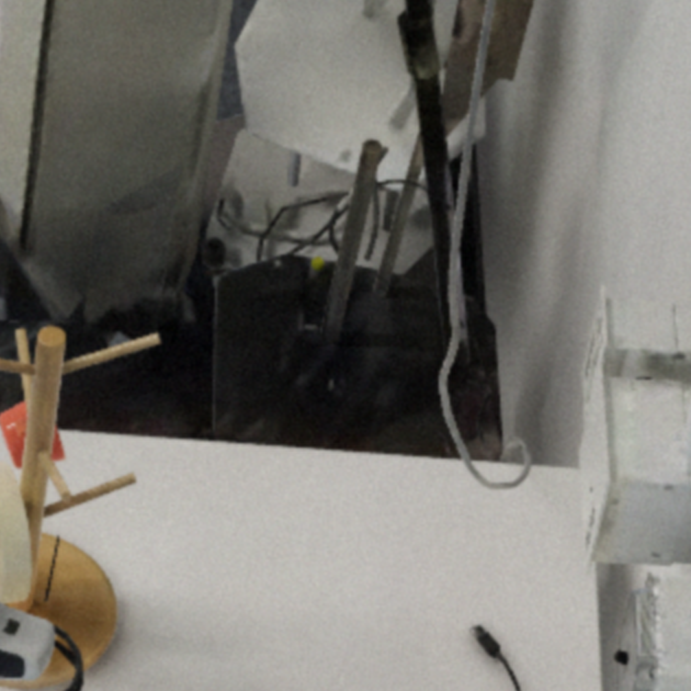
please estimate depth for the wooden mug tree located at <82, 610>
About 4.57 m

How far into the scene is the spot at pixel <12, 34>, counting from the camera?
About 5.19 m

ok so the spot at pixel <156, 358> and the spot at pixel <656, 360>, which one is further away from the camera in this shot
The spot at pixel <156, 358>

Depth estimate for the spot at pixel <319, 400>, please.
About 5.19 m

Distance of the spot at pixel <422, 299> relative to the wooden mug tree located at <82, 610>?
About 0.82 m

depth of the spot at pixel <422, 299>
About 5.28 m

